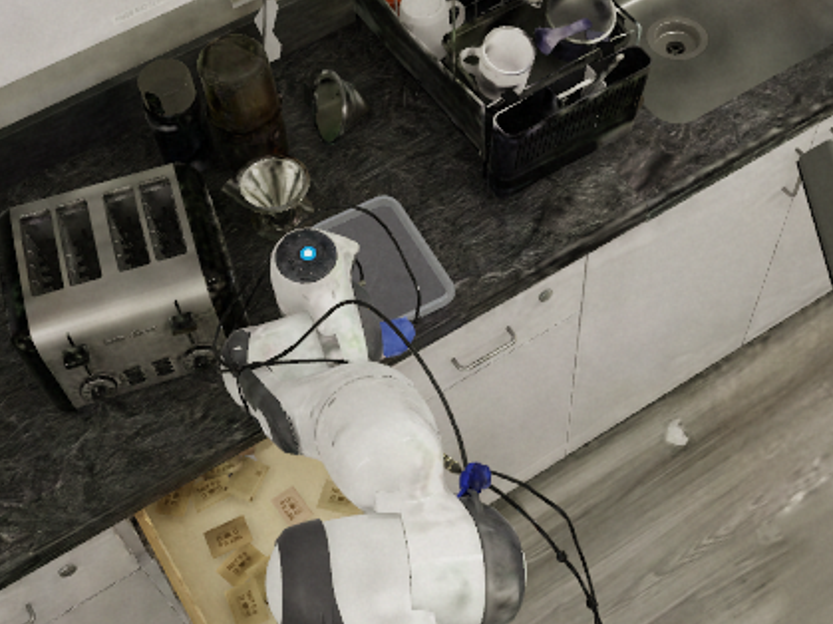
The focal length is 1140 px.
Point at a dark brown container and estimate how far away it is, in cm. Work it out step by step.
Pixel: (249, 84)
Edges: (207, 111), (277, 87)
Size in the image = √((277 − 207)² + (111 − 87)²) = 74 px
Actual size ≈ 11.0 cm
Depth = focal length × actual size ÷ size in the image = 1140 × 11.0 ÷ 74 = 169.5 cm
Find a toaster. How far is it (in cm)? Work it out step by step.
Pixel: (104, 312)
Edges: (6, 321), (230, 255)
Size in the image = √((230 − 6)² + (321 − 255)²) = 234 px
Actual size ≈ 29.3 cm
Depth = focal length × actual size ÷ size in the image = 1140 × 29.3 ÷ 234 = 142.7 cm
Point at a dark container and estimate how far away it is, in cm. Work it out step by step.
Pixel: (167, 110)
Edges: (149, 126), (202, 108)
Size in the image = √((202 − 149)² + (126 − 108)²) = 56 px
Actual size ≈ 8.3 cm
Depth = focal length × actual size ÷ size in the image = 1140 × 8.3 ÷ 56 = 169.0 cm
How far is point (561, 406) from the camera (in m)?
2.137
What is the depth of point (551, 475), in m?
2.448
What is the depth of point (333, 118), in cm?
183.4
